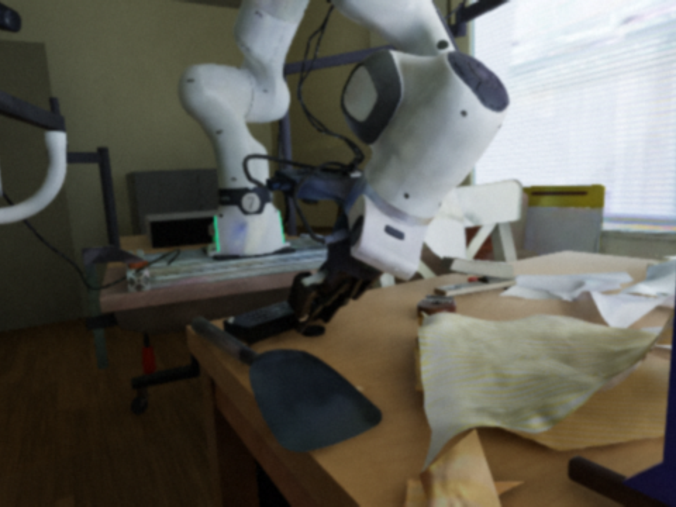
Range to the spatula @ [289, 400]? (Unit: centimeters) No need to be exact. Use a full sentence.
The spatula @ [289, 400] has a depth from the camera of 38 cm.
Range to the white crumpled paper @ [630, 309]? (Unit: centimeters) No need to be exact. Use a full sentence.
The white crumpled paper @ [630, 309] has a depth from the camera of 57 cm.
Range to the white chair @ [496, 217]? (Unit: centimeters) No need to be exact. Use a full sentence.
The white chair @ [496, 217] has a depth from the camera of 106 cm.
